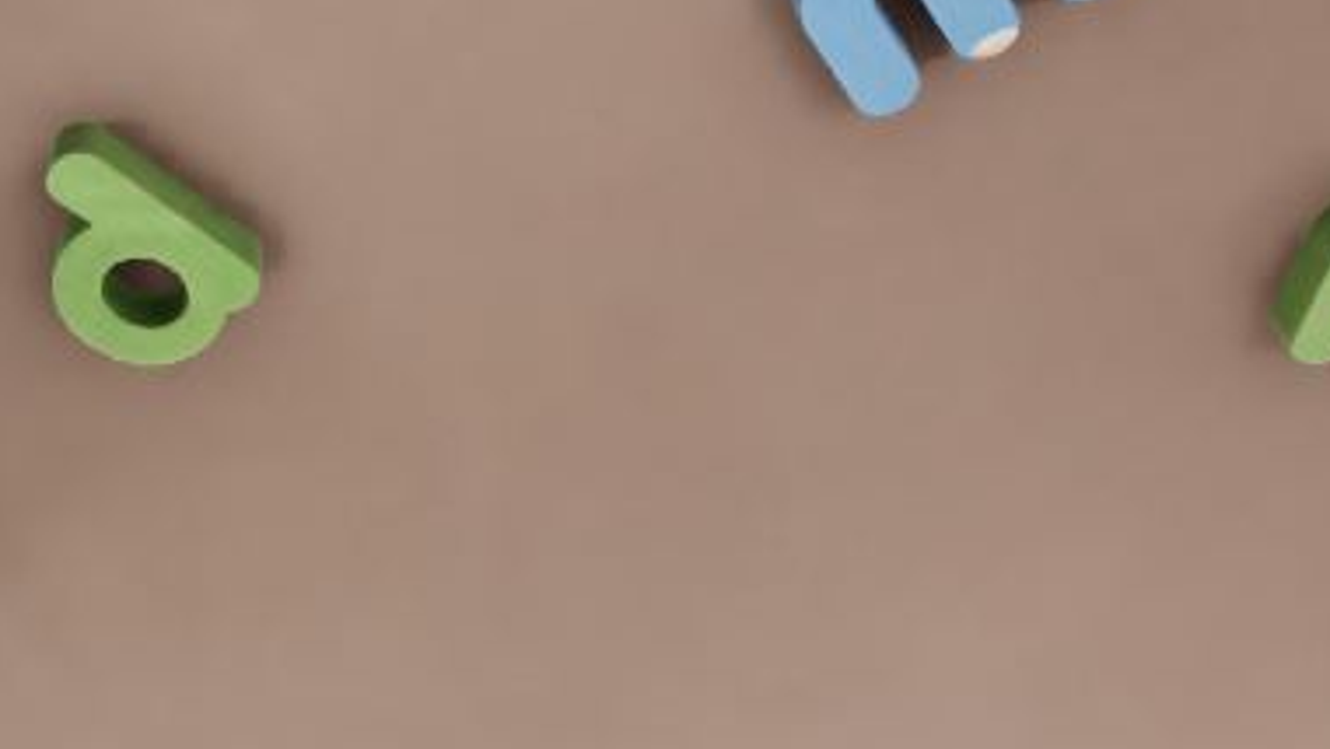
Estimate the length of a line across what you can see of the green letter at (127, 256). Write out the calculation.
Physical size ≈ 2.5 cm
Edges: (75, 331), (180, 182)
Size in pixels = √((180 - 75)² + (331 - 182)²) = 182 px
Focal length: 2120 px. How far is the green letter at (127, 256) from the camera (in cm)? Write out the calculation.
Distance from the camera = focal length × physical size / size in pixels = 2120 × 2.5 / 182 = 29.1 cm
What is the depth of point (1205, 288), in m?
0.292
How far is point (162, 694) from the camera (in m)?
0.334
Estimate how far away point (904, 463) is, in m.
0.309
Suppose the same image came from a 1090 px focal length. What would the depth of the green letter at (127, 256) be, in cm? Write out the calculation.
Distance from the camera = focal length × physical size / size in pixels = 1090 × 2.5 / 182 = 15.0 cm
